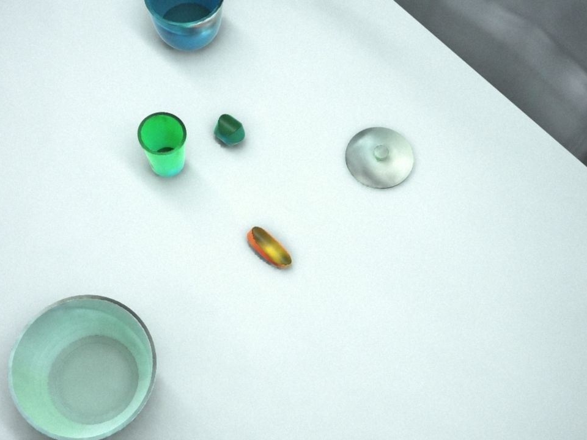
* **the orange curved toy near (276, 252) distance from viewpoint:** 105.3 centimeters.
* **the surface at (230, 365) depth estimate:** 101.4 centimeters.
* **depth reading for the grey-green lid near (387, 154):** 111.1 centimeters.
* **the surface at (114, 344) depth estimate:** 101.2 centimeters.
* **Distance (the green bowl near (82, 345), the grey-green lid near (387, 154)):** 45.6 centimeters.
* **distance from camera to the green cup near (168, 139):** 110.2 centimeters.
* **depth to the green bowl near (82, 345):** 101.1 centimeters.
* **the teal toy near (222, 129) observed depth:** 110.3 centimeters.
